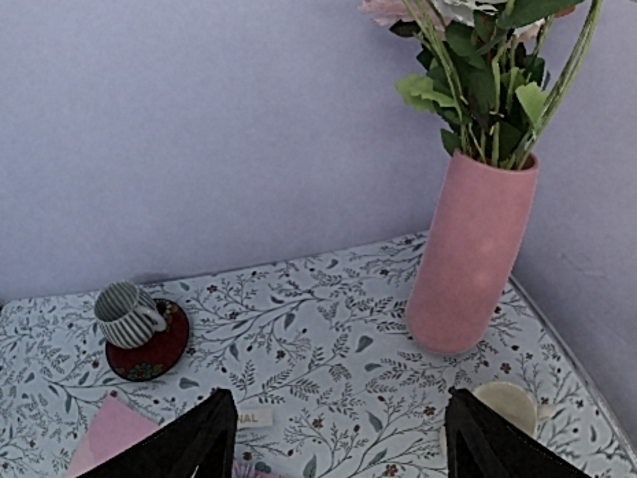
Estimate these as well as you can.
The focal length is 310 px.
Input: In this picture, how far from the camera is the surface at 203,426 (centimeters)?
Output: 6.8 cm
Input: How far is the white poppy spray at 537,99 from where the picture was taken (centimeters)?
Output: 16.6 cm
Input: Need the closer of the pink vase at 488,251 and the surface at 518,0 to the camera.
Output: The surface at 518,0
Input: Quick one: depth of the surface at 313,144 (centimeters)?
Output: 42.5 cm
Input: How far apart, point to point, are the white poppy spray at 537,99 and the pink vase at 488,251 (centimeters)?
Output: 14.8 cm
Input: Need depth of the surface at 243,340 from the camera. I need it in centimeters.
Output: 43.2 cm
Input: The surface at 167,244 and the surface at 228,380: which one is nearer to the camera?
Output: The surface at 228,380
